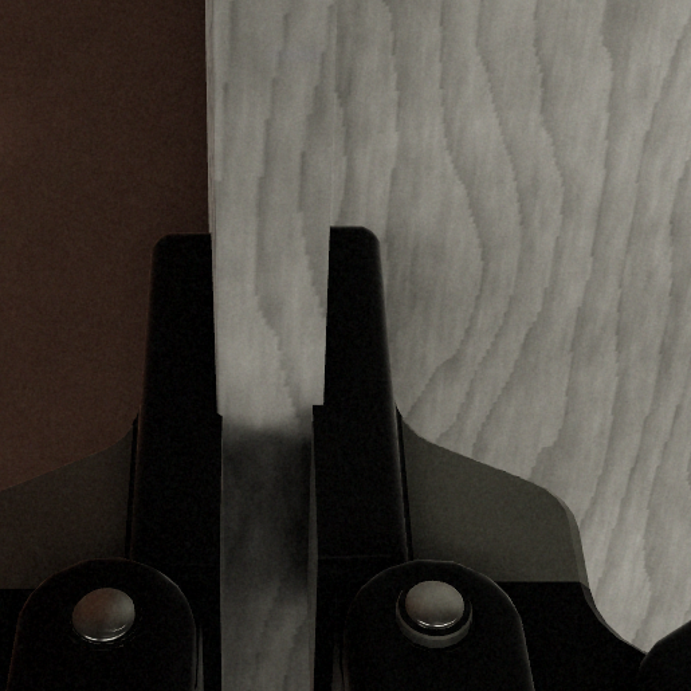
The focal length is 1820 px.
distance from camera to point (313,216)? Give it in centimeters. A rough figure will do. Around 13 cm.
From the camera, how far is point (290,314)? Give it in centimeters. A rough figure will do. It's 13 cm away.
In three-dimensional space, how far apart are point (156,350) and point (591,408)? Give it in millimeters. Straight line: 68 mm.
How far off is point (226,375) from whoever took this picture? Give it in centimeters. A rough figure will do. The depth is 14 cm.
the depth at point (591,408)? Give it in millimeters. It's roughly 197 mm from the lens.
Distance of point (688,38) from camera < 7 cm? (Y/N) N
